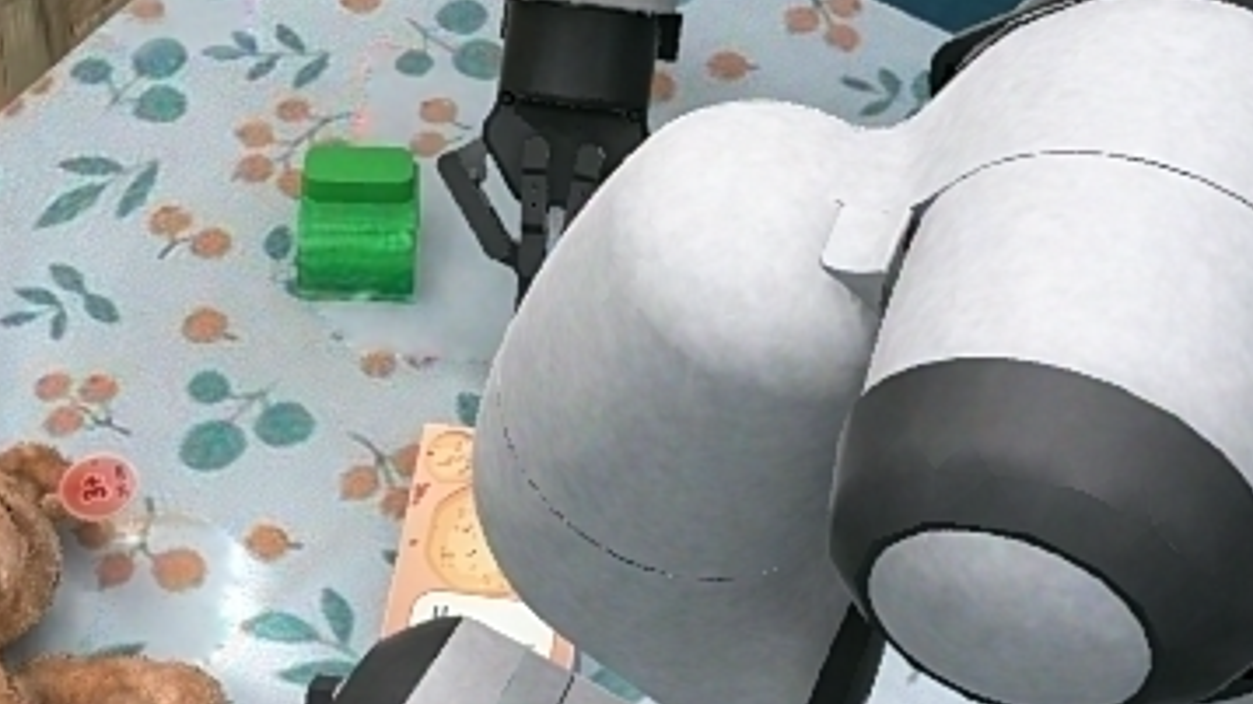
Operator: how wide would u say the green toy building block at x=376, y=204 is
(in m)
Robot: Approx. 0.07 metres
Operator: From where this photo was taken, how far away is the green toy building block at x=376, y=204 (m)?
Robot: Approx. 1.68 metres
